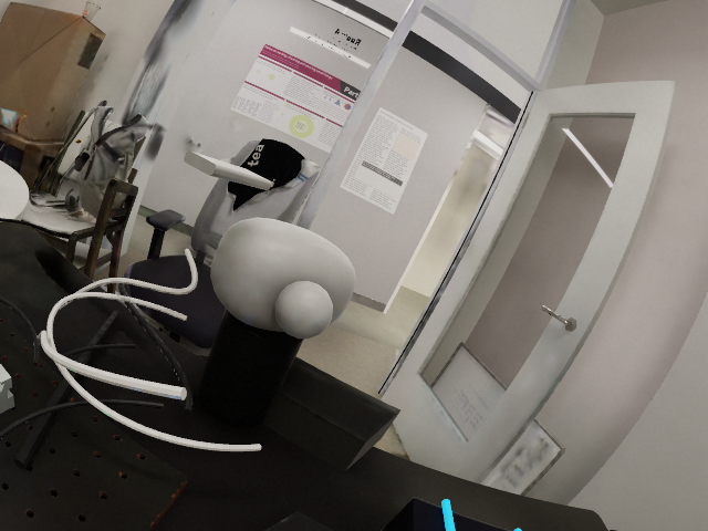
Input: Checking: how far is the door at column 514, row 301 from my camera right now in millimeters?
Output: 1413 millimetres
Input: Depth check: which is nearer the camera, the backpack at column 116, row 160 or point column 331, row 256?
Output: point column 331, row 256
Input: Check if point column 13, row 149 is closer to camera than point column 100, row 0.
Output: yes
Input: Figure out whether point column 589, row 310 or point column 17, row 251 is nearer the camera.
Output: point column 17, row 251
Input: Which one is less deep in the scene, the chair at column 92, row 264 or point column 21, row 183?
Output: point column 21, row 183
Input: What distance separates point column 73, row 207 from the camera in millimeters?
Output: 999 millimetres
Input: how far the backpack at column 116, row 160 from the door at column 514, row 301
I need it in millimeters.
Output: 1728 millimetres
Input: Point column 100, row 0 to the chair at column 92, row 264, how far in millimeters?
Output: 1463 millimetres
